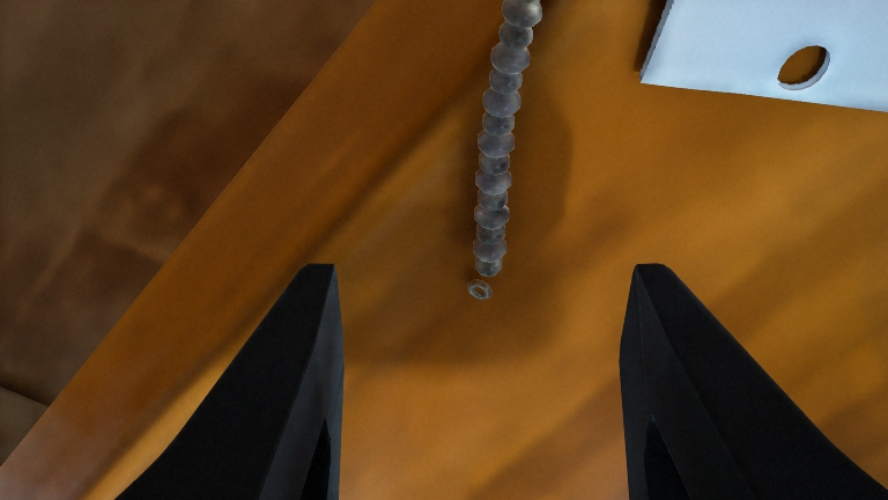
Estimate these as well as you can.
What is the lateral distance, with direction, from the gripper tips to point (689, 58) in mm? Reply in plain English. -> The lateral shift required before the jaws line up with point (689, 58) is 21 millimeters right.
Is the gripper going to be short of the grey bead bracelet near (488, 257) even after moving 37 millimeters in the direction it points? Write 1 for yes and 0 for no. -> 0
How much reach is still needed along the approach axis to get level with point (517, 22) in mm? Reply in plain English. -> Measured along the approach axis, the fingertips are short of point (517, 22) by 16 millimeters.
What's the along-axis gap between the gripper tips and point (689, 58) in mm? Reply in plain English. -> The gripper's remaining advance to be level with point (689, 58) is 17 millimeters.
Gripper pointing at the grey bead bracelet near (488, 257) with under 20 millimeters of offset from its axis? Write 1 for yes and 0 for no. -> 1
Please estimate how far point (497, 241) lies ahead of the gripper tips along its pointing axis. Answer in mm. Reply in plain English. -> Measured along the approach axis, the fingertips are short of point (497, 241) by 16 millimeters.
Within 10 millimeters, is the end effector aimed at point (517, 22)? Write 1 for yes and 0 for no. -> 0
